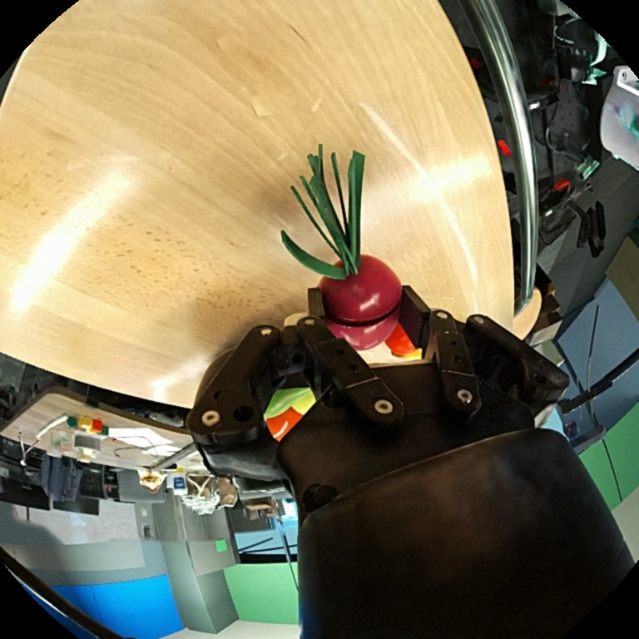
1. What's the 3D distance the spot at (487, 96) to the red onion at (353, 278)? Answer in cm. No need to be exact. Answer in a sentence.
The distance from the spot at (487, 96) to the red onion at (353, 278) is 38 centimeters.
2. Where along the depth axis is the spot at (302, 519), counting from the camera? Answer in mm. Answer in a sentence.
The spot at (302, 519) is at a depth of 49 millimeters.
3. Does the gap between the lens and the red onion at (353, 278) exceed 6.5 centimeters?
Yes
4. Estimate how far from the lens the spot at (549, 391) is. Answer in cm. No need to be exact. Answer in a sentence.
The camera is separated from the spot at (549, 391) by 7 centimeters.
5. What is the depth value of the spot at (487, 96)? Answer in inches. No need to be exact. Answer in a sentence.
The distance from the camera to the spot at (487, 96) is 10 inches.
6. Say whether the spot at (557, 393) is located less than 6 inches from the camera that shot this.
Yes
